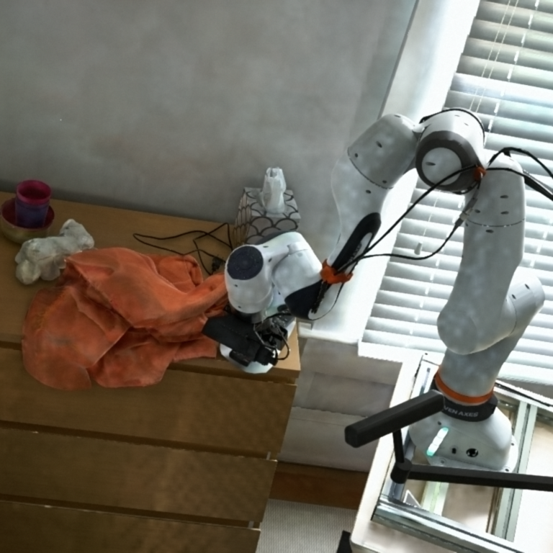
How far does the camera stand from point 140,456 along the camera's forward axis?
288.2cm

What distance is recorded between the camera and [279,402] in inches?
110.32

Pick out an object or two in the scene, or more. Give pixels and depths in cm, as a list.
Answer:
- bowl [14,232]: 284.3 cm
- orange towel [140,307]: 262.9 cm
- dresser drawer [150,471]: 291.6 cm

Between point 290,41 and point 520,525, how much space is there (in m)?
1.115

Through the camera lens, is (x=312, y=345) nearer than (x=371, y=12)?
No

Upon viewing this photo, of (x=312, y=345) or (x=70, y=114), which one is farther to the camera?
(x=312, y=345)

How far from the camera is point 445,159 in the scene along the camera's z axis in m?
2.236

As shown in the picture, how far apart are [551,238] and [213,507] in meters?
1.002

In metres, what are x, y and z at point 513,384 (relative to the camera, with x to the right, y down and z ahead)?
(0.616, 0.281, 3.404)

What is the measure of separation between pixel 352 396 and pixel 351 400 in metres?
0.016

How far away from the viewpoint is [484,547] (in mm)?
2450

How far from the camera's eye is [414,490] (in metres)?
2.582

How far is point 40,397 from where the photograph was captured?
9.059 feet

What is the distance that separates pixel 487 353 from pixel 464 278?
188 mm

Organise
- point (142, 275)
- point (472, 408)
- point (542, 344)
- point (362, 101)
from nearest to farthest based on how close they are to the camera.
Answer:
point (472, 408), point (142, 275), point (362, 101), point (542, 344)

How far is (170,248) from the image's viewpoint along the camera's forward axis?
297.3 cm

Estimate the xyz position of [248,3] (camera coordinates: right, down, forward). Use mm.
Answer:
(-60, -574, 2753)

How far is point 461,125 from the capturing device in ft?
7.522
